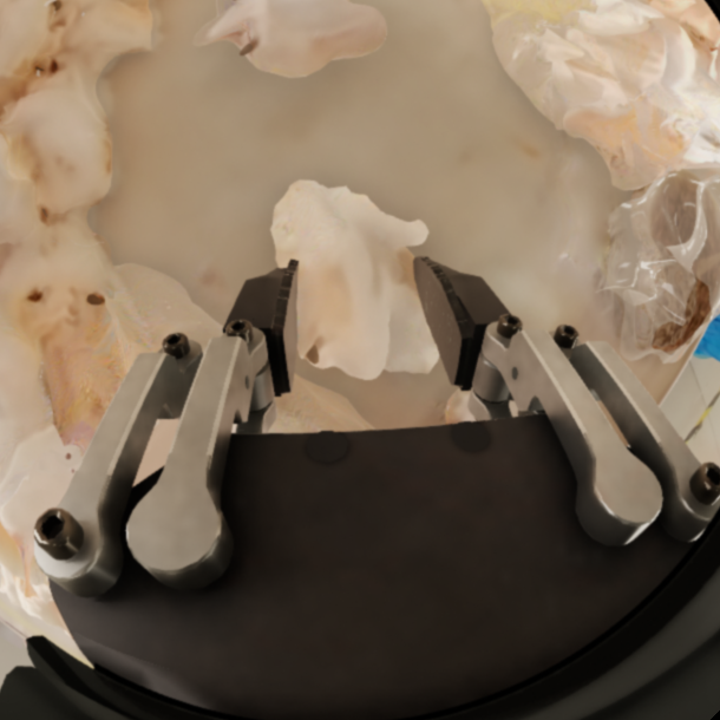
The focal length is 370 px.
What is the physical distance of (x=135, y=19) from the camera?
0.088 metres

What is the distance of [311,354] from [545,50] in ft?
0.494

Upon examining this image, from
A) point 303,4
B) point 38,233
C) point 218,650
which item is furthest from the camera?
point 38,233

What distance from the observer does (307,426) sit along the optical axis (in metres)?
0.135

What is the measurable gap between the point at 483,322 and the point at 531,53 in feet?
0.386

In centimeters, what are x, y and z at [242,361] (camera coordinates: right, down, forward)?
(-2.0, 0.0, 6.0)

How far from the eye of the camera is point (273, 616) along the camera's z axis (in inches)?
1.21

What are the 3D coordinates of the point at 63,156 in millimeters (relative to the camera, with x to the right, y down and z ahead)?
(-110, -73, 89)

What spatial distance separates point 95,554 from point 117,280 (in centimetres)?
13.9

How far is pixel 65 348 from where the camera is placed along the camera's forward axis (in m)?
0.110

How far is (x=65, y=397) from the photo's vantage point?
0.309ft

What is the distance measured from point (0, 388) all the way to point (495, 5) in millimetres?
254

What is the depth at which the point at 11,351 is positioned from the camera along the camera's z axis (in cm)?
8.5

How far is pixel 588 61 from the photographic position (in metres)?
0.096

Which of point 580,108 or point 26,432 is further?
point 580,108

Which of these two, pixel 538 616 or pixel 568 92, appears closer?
pixel 538 616

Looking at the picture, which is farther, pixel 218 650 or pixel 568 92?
pixel 568 92

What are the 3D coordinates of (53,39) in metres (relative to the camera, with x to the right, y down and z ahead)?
(-0.121, -0.125, 0.067)

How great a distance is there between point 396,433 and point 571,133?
148 millimetres

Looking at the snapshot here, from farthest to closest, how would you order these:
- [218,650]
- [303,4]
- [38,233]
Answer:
[38,233] > [303,4] > [218,650]

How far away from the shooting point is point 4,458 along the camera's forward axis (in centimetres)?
7.3

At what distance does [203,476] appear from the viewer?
3.7 cm

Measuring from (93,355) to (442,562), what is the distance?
0.124 meters
